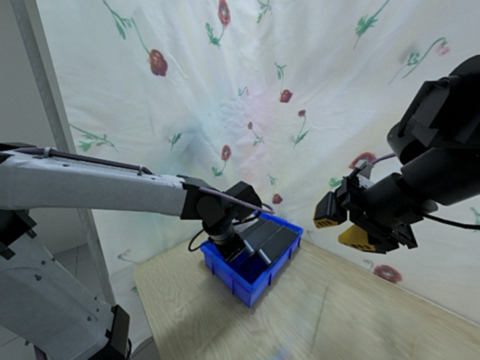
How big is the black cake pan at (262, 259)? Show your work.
Physical size ≈ 21.8 cm
Edges: (250, 271), (291, 230)
Size in the image = √((291 − 250)² + (271 − 230)²) = 58 px
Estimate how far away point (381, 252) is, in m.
0.222
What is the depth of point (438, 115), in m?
0.126
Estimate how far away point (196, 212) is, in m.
0.244
